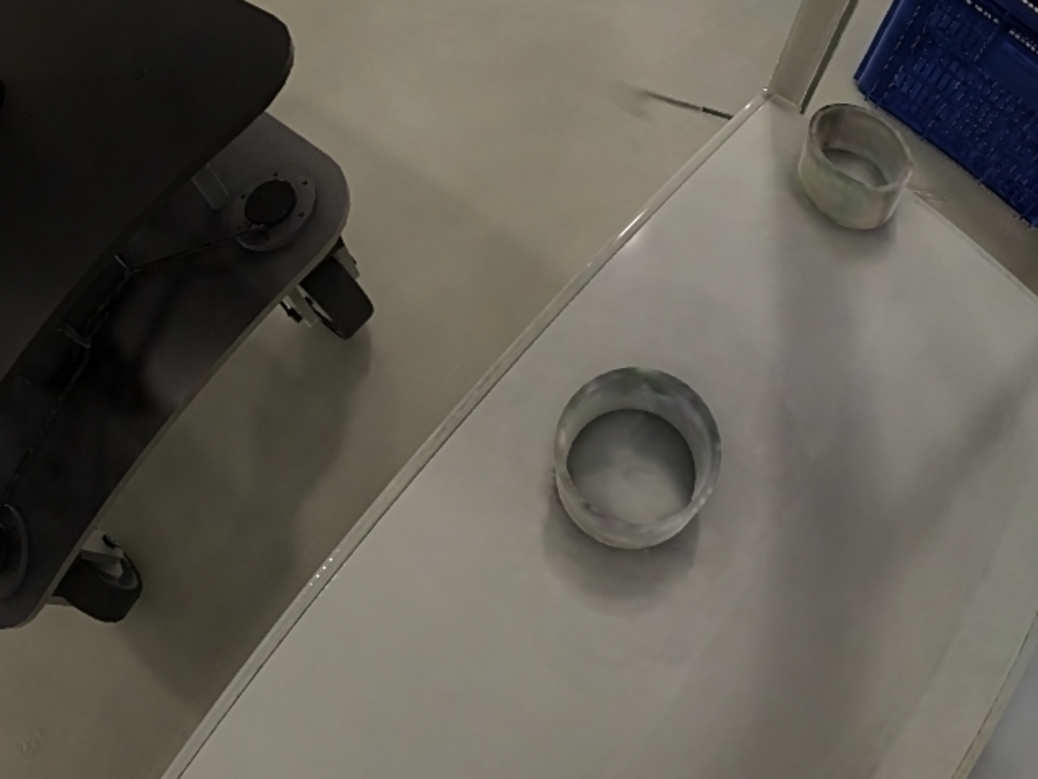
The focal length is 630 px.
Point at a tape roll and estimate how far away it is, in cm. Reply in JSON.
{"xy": [616, 533], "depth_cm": 30.6}
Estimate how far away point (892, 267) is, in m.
0.421
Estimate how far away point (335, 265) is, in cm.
58.7
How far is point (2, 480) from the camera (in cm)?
39.4
